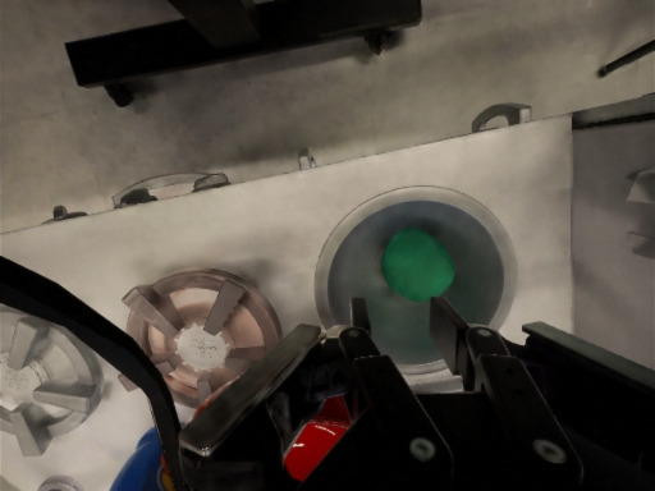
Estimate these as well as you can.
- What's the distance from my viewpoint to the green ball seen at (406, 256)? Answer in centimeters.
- ~26.1 cm
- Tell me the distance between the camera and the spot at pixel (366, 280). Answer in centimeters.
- ~31.8 cm
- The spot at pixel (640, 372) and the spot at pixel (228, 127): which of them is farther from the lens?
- The spot at pixel (228, 127)
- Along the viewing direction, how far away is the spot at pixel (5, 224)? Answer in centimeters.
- ~70.7 cm
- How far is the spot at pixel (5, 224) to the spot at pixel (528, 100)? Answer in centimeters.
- ~113.9 cm
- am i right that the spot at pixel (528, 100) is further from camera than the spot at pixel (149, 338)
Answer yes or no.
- Yes
